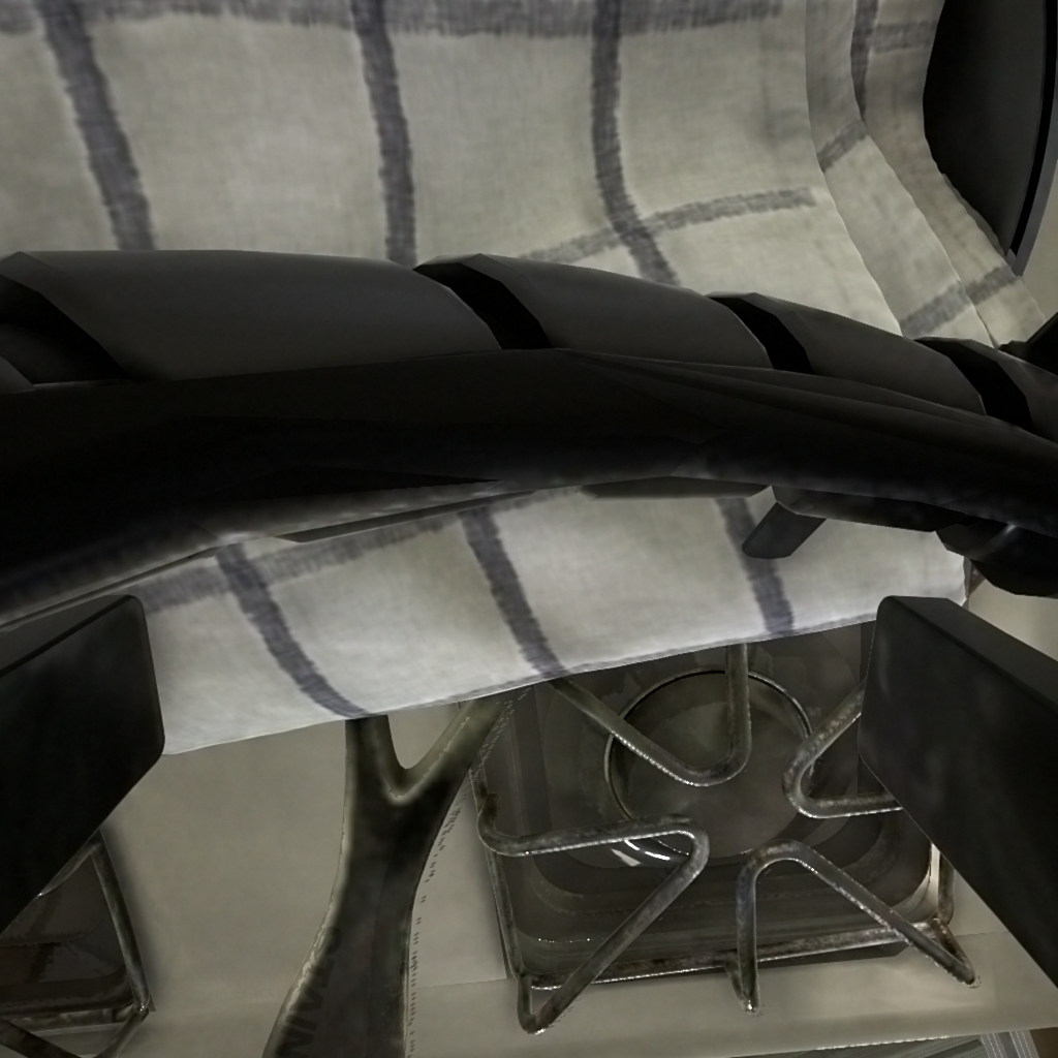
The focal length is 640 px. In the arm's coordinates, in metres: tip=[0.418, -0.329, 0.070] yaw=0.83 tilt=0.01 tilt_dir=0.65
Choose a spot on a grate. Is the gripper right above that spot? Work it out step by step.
Grate: at (747, 982)
Where the gripper would land: (518, 587)
Error right in the picture ≈ 0.094 m
Error up in the picture ≈ -0.217 m
Picture right, in the arm's axes = (cos(yaw), sin(yaw)) = (cos(0.83), sin(0.83)) = (0.675, 0.738)
Picture up, in the arm's axes = (-sin(yaw), cos(yaw)) = (-0.738, 0.675)
Move = error right × picture right + error up × picture up = 0.094 × (0.675, 0.738) + (-0.217) × (-0.738, 0.675) = (0.224, -0.077) m
New position = tip + move = (0.418, -0.329) + (0.224, -0.077) = (0.642, -0.406) m
Distance to move = √(0.224² + (-0.077)²) = 0.237 m
Lined up (within 0.02 m)? 0.237 ≥ 0.02, so no
